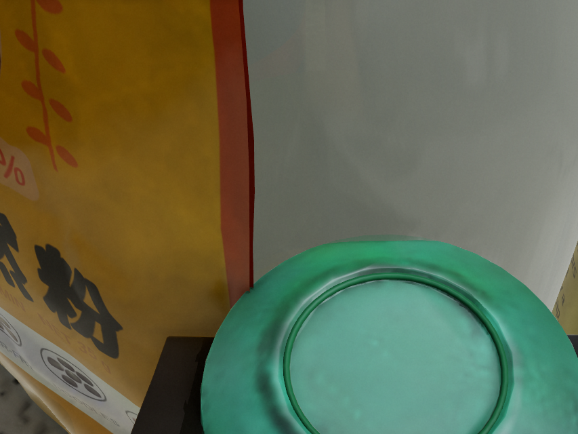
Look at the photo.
Q: What depth does the camera see point 144,224 at?
A: Around 9.5 cm
Q: What depth does the camera see point 133,97 at?
A: Around 8.3 cm
Q: Estimate the camera's range to point 173,240.
A: Around 9.3 cm
